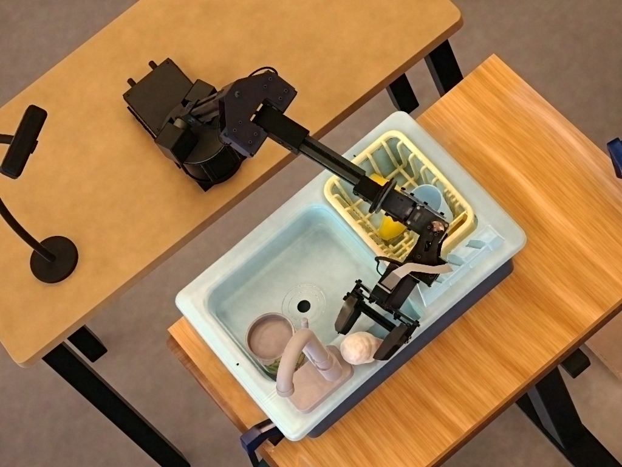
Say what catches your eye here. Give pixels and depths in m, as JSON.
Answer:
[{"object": "yellow dish rack", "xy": [465, 220], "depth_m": 2.338}, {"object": "ice cream cone", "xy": [360, 348], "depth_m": 2.225}, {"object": "toy faucet spout", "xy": [282, 383], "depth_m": 2.120}]

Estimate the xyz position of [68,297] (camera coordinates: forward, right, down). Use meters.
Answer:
(2.558, -0.341, 0.089)

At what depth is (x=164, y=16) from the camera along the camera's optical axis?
2720 millimetres

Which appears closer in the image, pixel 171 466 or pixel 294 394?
pixel 294 394

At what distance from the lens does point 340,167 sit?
2.23 metres

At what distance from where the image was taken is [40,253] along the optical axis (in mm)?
2549

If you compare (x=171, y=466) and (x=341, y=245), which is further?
(x=171, y=466)

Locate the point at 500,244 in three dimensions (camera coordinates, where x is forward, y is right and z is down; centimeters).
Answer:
(228.5, 23.8, 1.3)

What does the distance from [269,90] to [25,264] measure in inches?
21.81

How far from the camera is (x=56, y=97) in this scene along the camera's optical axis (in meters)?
2.71

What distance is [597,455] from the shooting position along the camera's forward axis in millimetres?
2886

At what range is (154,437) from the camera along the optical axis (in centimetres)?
299.0

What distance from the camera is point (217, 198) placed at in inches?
100.80

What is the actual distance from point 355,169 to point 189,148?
344mm

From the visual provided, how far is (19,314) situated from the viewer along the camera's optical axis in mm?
2568

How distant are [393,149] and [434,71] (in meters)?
0.35

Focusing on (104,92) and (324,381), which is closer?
(324,381)

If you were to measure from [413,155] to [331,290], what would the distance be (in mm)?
206
